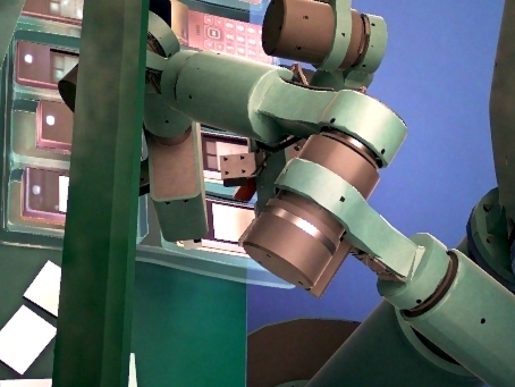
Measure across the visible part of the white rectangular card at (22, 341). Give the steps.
True size: about 4.1 cm
Endpoints: (4, 326), (39, 355)
Size in the image = sqrt((39 - 4)^2 + (355 - 326)^2) = 45 px
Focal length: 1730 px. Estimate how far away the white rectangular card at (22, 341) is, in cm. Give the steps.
Distance from the camera = focal length * true size / size in the image = 1730 * 4.1 / 45 = 157.6 cm
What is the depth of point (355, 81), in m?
1.521
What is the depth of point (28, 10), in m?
1.787
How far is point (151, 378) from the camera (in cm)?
162.0
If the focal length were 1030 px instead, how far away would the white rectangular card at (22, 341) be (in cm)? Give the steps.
Distance from the camera = focal length * true size / size in the image = 1030 * 4.1 / 45 = 93.8 cm
